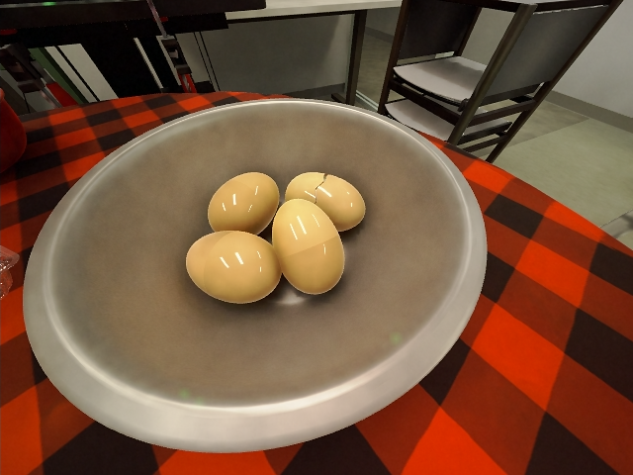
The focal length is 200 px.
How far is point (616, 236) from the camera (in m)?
0.866
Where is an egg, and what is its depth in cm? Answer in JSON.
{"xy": [318, 248], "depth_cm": 11.3}
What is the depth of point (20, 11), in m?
0.269
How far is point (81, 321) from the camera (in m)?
0.065
